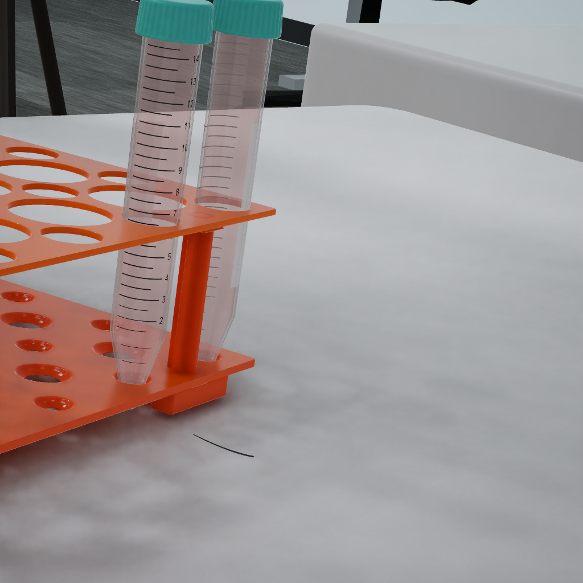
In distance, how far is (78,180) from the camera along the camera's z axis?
85.7 cm

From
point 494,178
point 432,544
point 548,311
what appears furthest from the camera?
point 494,178

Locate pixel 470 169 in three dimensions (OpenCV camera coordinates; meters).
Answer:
(0.092, -0.063, 1.010)

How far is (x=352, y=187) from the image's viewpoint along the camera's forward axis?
0.925m

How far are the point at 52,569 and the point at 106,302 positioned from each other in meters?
0.232

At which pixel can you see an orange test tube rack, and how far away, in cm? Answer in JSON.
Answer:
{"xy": [23, 416], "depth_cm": 52.1}

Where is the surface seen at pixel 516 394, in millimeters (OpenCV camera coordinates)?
(73, 33, 636)

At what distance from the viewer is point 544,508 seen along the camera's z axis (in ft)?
1.756

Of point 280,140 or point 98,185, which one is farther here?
point 280,140

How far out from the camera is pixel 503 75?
5.749ft

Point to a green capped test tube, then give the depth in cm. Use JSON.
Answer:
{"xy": [232, 139], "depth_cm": 57.1}

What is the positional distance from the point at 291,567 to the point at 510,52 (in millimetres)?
1457

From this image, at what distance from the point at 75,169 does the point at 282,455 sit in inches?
4.74

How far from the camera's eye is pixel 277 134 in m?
1.032

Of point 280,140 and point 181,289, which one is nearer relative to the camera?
point 181,289

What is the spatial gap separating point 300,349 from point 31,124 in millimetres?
357

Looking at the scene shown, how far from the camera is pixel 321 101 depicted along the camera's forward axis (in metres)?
1.906

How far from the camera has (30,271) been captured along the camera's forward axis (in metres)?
0.700

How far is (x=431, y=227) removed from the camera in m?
0.862
